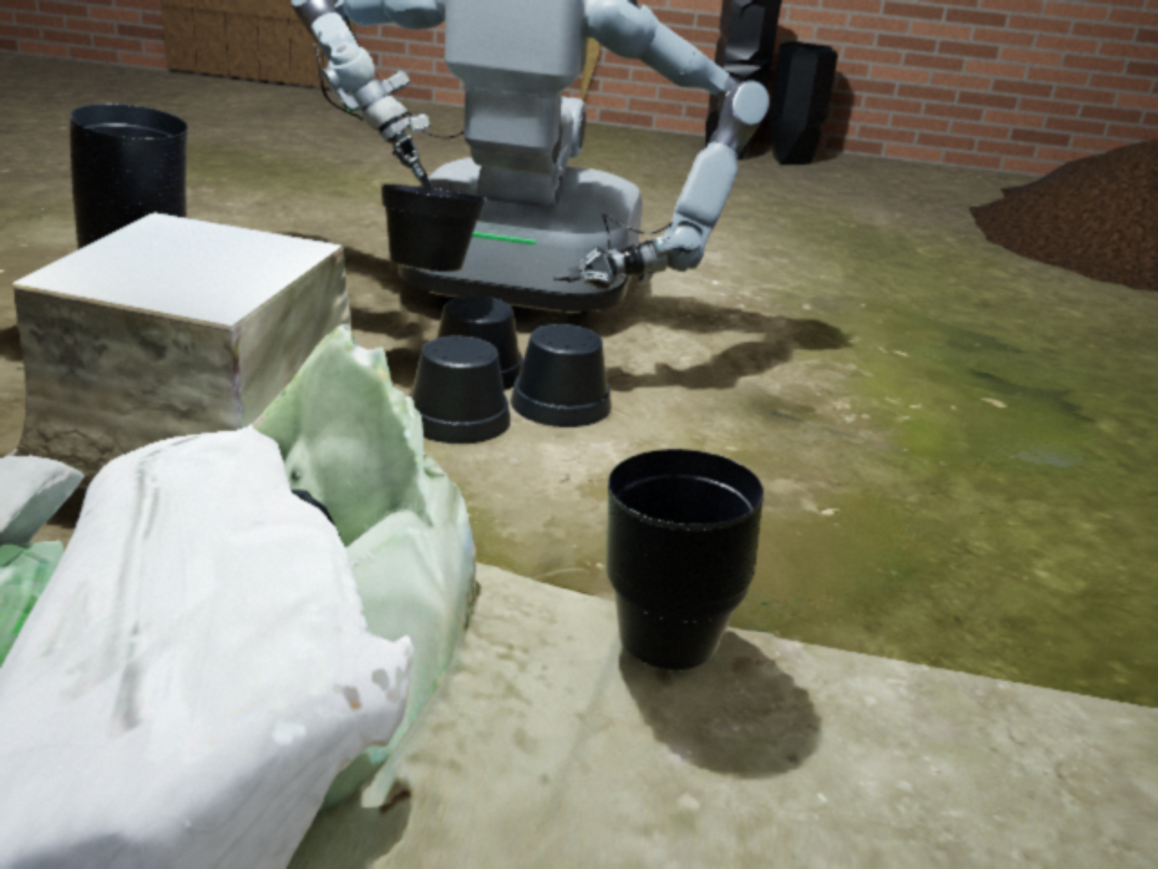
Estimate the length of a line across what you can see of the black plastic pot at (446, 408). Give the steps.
True size ≈ 22.9 cm
Edges: (459, 336), (459, 443)
Size in the image = 443 − 336 = 107 px
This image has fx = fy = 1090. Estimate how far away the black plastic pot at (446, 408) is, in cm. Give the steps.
Depth = focal length × true size / size in the image = 1090 × 22.9 / 107 = 233.3 cm
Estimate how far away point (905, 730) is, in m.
1.57
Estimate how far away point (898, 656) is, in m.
1.71
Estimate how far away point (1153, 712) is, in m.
1.65
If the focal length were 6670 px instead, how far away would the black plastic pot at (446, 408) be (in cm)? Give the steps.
Depth = focal length × true size / size in the image = 6670 × 22.9 / 107 = 1427.5 cm
